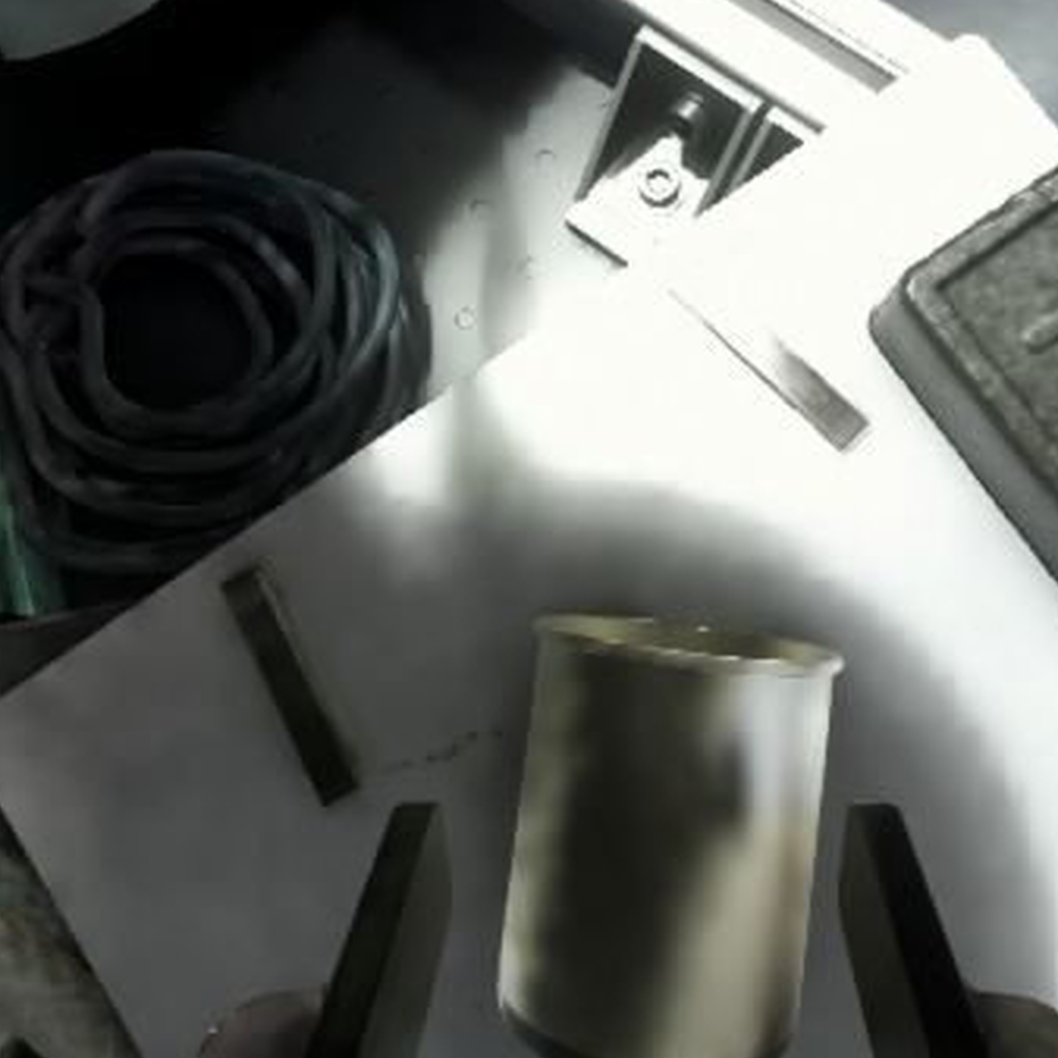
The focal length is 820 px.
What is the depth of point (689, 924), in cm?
13.1
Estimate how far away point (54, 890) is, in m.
0.190
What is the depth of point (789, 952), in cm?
14.1
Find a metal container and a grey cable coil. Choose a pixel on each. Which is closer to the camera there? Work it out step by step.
Metal container: pixel (673, 836), depth: about 13.1 cm
Grey cable coil: pixel (199, 196), depth: about 25.3 cm
Depths: 13.1 < 25.3
Closer: metal container
